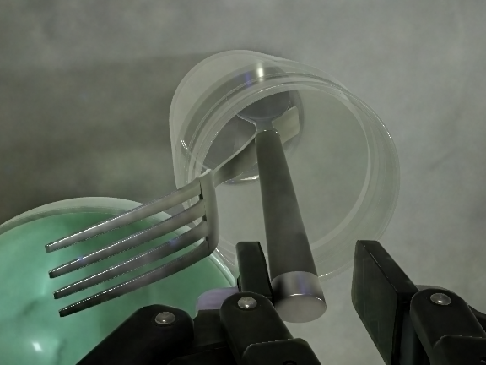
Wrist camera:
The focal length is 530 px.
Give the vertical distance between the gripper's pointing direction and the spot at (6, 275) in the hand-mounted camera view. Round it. Down 5 cm
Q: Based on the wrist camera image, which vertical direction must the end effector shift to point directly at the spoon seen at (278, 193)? Up
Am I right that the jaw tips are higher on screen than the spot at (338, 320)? Yes
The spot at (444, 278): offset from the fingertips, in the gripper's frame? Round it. Right 12 cm, down 8 cm and forward 15 cm
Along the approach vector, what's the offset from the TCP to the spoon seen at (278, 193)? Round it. Approximately 3 cm
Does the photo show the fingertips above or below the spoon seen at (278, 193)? Below
